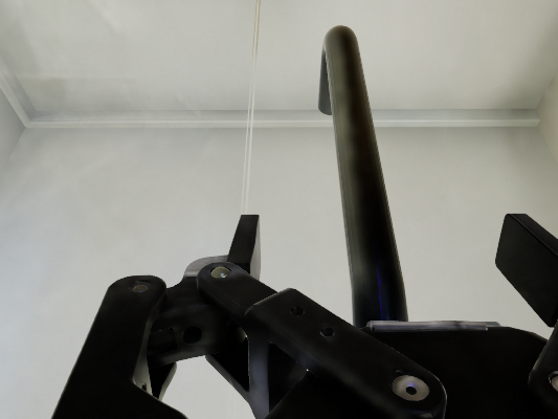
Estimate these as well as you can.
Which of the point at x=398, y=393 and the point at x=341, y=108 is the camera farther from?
point at x=341, y=108
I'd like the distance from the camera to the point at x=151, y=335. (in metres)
0.109
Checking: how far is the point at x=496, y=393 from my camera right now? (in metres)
0.077
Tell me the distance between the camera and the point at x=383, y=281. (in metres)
0.147
